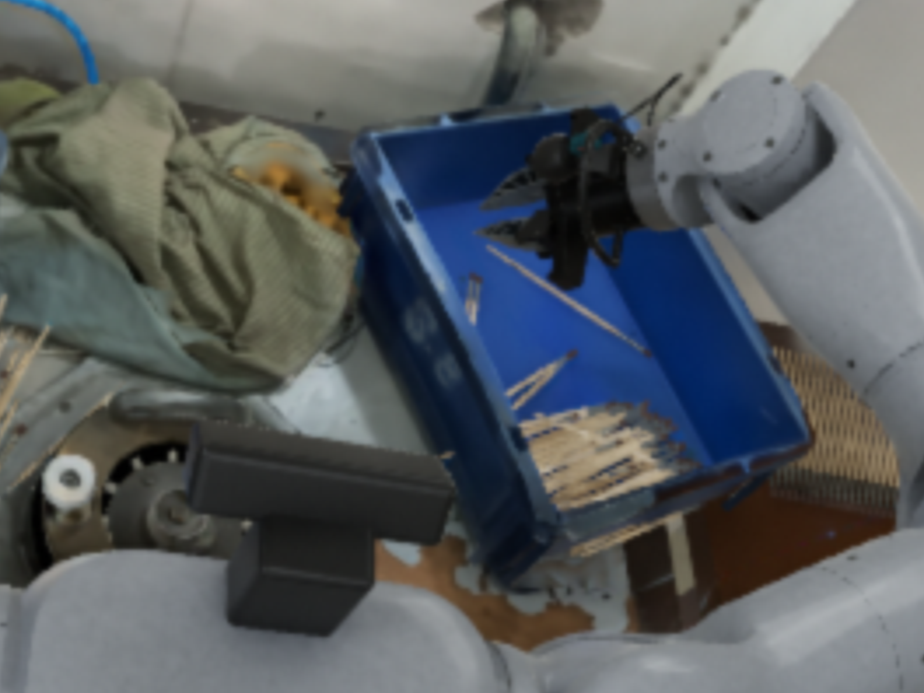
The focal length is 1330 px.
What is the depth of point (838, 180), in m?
0.843
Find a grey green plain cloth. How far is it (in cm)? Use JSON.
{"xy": [61, 246], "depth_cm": 113.9}
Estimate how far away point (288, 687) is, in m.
0.576
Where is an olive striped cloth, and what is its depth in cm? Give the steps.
Position in the image: (239, 274)
Opposite edges: (80, 93), (336, 325)
Size in pixels = √((336 - 80)² + (325 - 93)²) = 345 px
Actual size ≈ 31.5 cm
Distance = focal length · actual size / size in pixels = 1330 · 31.5 / 345 = 121.4 cm
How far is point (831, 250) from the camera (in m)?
0.838
